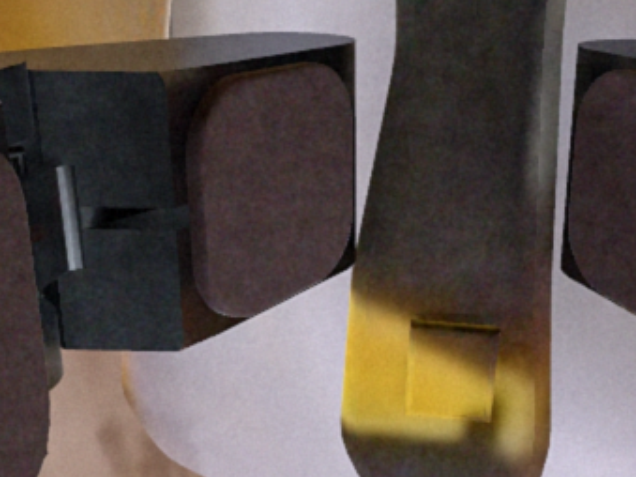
Which is the closer of the two, the spot at x=451, y=265 or the spot at x=96, y=198? Format: JSON
Answer:
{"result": "spot at x=96, y=198"}
Camera-to-spot at x=49, y=64 range, in mm? Format: JSON
Answer:
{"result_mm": 110}
i need the depth for the spot at x=295, y=74
In mm, please. Format: JSON
Answer:
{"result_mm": 119}
